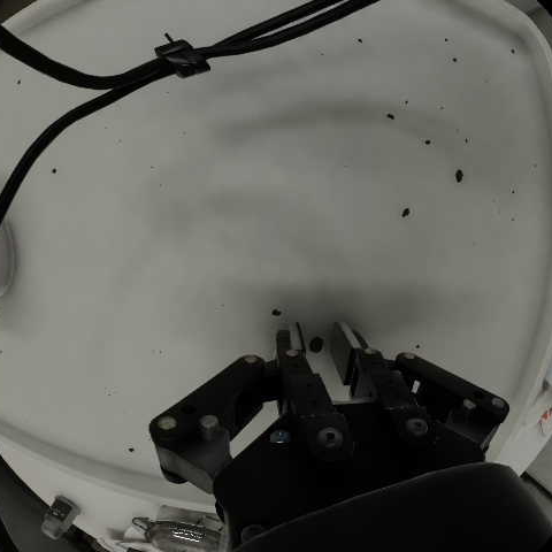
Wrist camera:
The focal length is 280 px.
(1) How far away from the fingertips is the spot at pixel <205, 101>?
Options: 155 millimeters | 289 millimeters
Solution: 155 millimeters
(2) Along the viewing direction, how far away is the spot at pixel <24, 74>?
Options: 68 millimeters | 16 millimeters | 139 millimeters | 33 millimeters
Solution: 139 millimeters
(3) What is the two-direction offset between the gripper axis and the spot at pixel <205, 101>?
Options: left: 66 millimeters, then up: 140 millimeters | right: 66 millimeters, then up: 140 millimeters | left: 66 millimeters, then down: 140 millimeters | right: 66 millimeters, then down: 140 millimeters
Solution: left: 66 millimeters, then up: 140 millimeters
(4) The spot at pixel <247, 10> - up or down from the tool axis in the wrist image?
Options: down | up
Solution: up
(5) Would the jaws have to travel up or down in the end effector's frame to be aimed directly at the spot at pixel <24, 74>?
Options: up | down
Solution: up
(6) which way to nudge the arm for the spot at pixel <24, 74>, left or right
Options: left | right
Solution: left
